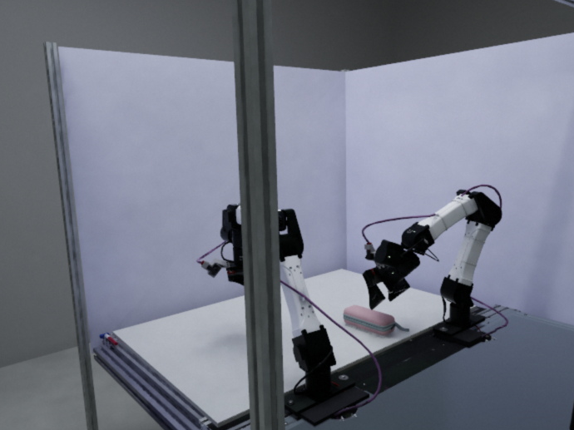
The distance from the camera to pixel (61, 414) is 251 cm.
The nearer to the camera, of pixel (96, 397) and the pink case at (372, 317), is the pink case at (372, 317).
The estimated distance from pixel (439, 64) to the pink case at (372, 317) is 100 cm.
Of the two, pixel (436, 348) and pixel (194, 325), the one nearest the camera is pixel (436, 348).
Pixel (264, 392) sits 71 cm from the camera.
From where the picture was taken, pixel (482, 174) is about 177 cm away.
